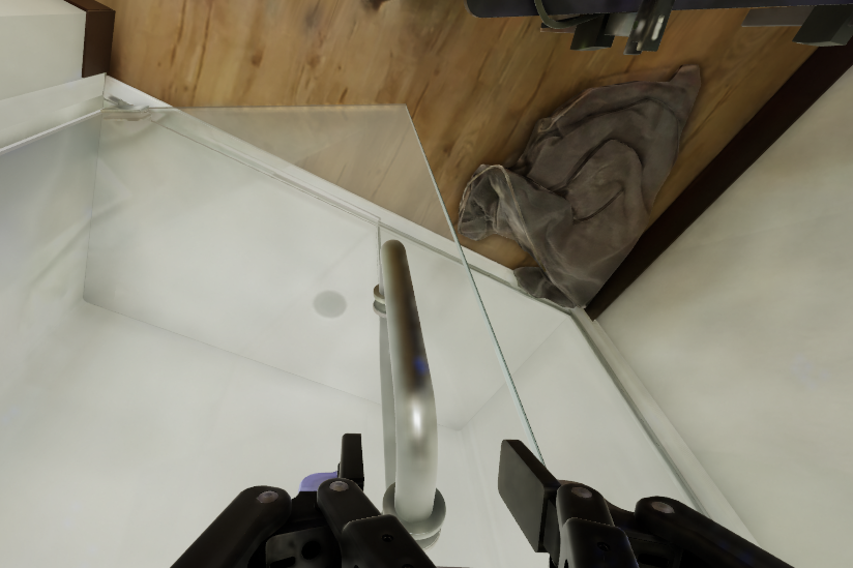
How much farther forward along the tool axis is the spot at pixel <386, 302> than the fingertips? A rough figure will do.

11 centimetres or so.

